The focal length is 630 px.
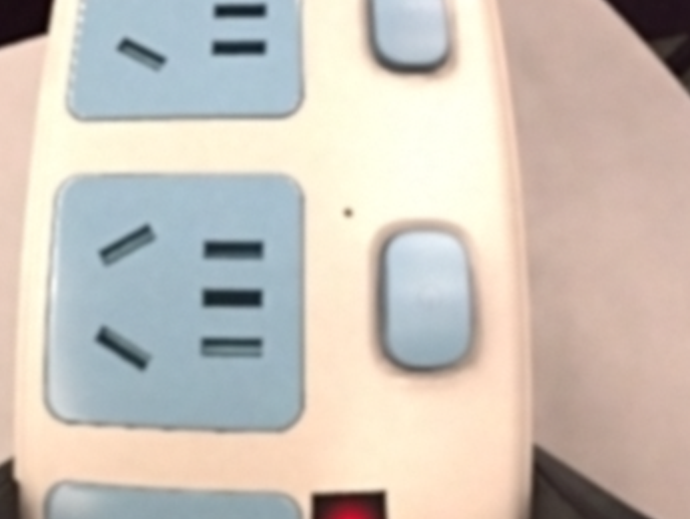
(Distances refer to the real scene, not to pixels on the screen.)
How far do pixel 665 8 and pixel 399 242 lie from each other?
1612 millimetres

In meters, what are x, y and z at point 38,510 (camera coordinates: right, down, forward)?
(-0.040, 0.034, 0.072)

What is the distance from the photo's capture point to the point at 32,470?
0.07 metres

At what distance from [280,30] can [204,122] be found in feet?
0.06

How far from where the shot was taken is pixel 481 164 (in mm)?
87

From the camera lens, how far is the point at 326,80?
0.283 ft

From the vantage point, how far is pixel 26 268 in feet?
0.26

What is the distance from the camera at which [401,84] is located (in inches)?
3.44

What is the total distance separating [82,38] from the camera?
0.08 metres

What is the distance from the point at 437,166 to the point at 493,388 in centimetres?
3.1

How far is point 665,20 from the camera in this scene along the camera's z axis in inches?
54.08

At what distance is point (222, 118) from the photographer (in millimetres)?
84

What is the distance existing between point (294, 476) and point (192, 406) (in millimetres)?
16

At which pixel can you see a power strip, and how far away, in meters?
[208,66], 0.085 meters

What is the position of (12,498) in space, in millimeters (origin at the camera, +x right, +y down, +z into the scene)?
(-43, 32, 71)
